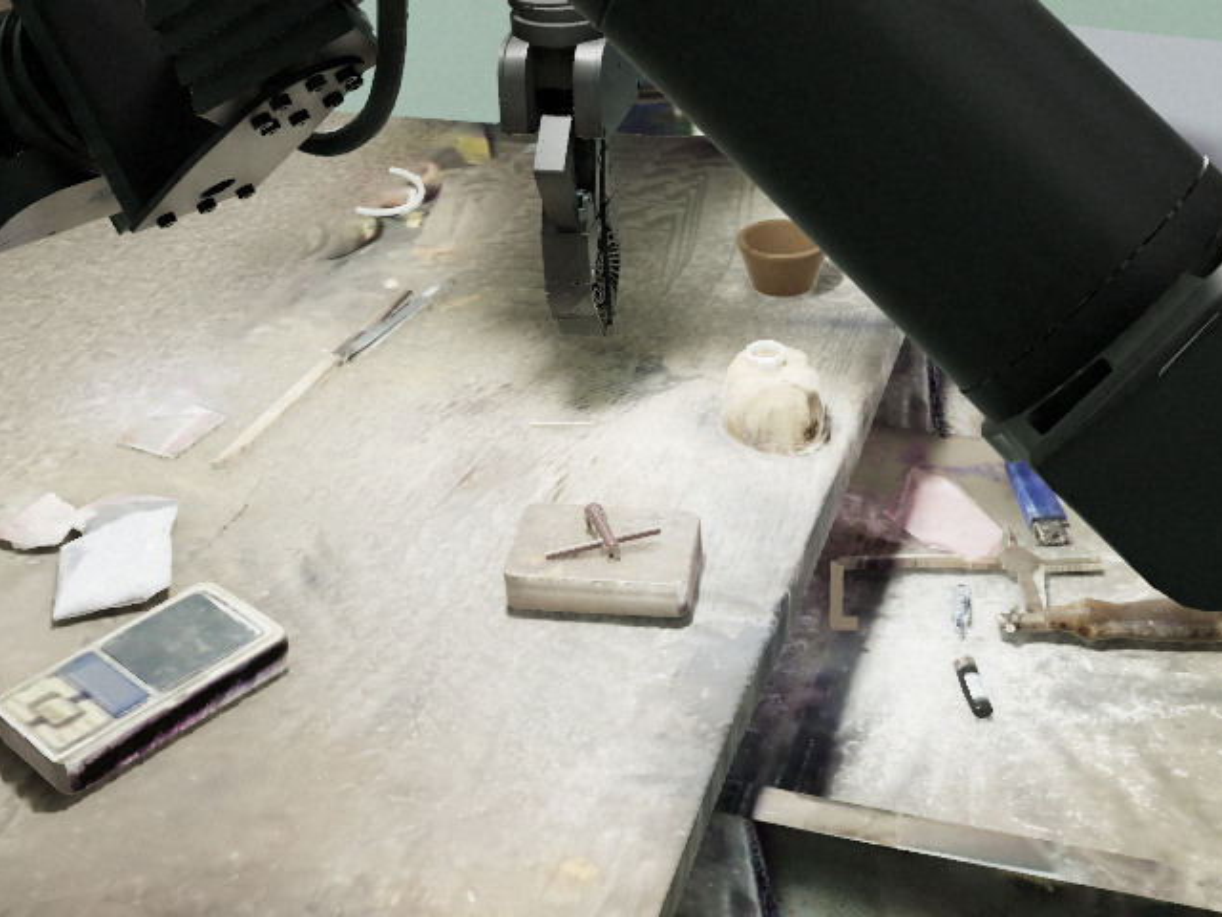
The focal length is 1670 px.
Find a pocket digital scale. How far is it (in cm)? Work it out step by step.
Position in the image: (111, 682)
Opposite edges: (20, 756), (259, 612)
Size in pixels = sqrt((259 - 20)^2 + (756 - 612)^2) = 279 px
Actual size: about 11.9 cm
Distance = focal length * actual size / size in pixels = 1670 * 11.9 / 279 = 71.2 cm
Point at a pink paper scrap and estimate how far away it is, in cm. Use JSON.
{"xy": [923, 516], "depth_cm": 100.7}
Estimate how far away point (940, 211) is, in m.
0.36
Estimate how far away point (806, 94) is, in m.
0.36
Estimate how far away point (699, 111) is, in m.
0.38
